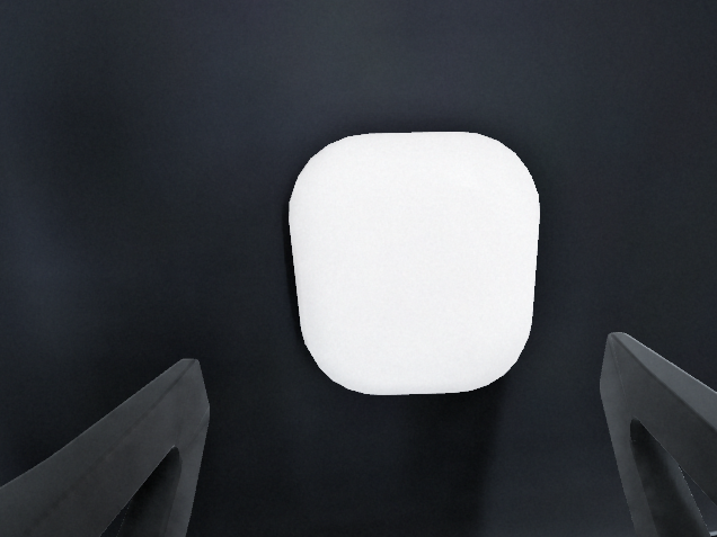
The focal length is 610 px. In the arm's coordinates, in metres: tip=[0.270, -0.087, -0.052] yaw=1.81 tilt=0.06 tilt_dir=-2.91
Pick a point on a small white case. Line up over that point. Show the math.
Small white case: pixel (404, 307)
Going straight down, the gripper lands at: (403, 322)
Error right in the picture ~ 0.000 m
Error up in the picture ~ 0.004 m
Picture right, in the arm's axes = (cos(yaw), sin(yaw)) = (cos(1.81), sin(1.81)) = (-0.237, 0.972)
Picture up, in the arm's axes = (-sin(yaw), cos(yaw)) = (-0.972, -0.237)
Move = error right * picture right + error up * picture up = 0.000 * (-0.237, 0.972) + 0.004 * (-0.972, -0.237) = (-0.004, -0.001) m
Target = tip + move = (0.270, -0.087) + (-0.004, -0.001) = (0.266, -0.088) m
Distance to move = sqrt((-0.004)**2 + (-0.001)**2) = 0.004 m
Lined up before the move (within 0.02 m)? 0.004 < 0.02, so yes
